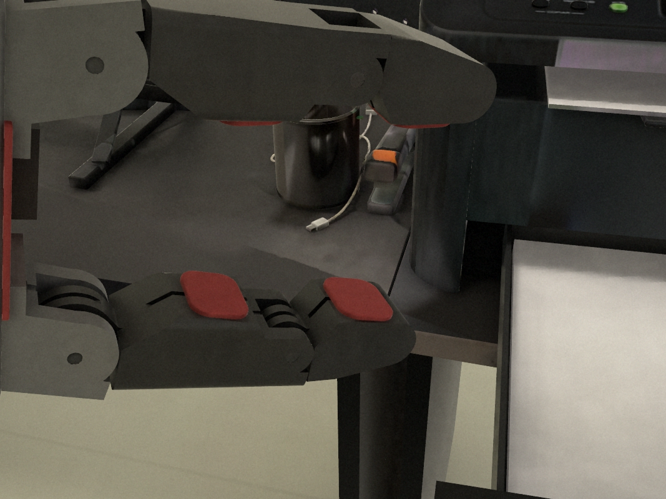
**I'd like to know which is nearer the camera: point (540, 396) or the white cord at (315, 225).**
Point (540, 396)

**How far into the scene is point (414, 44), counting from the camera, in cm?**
28.9 cm

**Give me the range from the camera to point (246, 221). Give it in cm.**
74.7 cm

